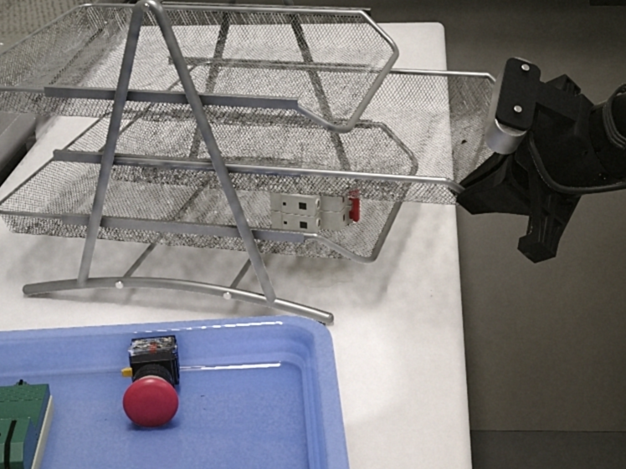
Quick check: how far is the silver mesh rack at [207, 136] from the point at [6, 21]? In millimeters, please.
692mm.
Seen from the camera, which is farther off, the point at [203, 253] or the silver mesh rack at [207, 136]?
The point at [203, 253].
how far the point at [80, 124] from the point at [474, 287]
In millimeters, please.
860mm.
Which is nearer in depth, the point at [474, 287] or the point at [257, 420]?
The point at [257, 420].
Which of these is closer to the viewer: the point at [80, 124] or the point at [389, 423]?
The point at [389, 423].
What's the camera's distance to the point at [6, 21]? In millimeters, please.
1541mm.
